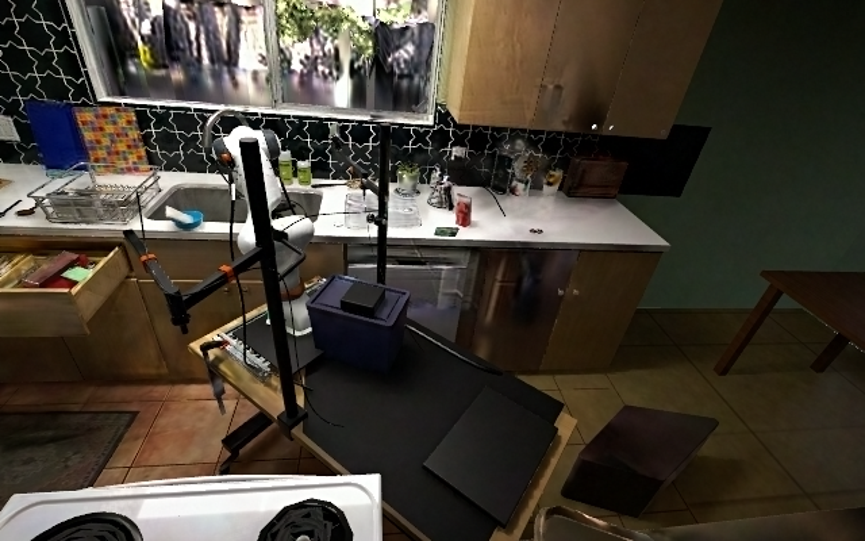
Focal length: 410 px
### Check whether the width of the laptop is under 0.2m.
no

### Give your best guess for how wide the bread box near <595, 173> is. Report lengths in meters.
around 0.33m

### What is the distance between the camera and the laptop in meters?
around 1.21m

